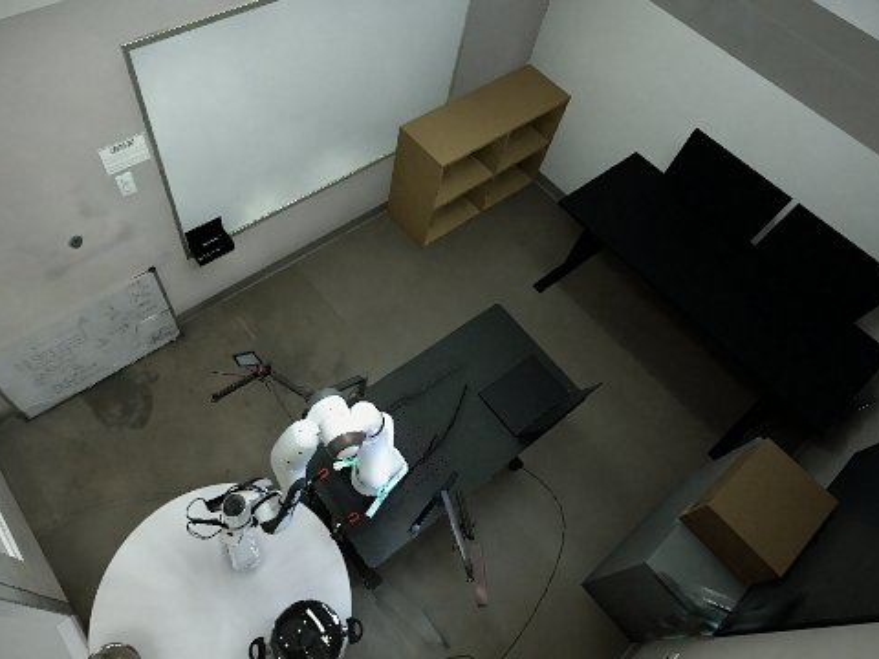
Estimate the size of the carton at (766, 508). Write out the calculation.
Physical span ≈ 49.0 cm
Edge pixels: (725, 554), (803, 468)
Apparent span = √((803 - 725)² + (554 - 468)²) = 116 px
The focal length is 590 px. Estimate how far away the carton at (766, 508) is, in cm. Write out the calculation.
Depth = focal length × physical span / apparent span = 590 × 49.0 / 116 = 249.2 cm
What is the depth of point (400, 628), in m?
2.810
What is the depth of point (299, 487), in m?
1.745
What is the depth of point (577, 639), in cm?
287.1
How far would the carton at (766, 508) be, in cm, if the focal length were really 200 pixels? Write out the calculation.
Depth = focal length × physical span / apparent span = 200 × 49.0 / 116 = 84.5 cm
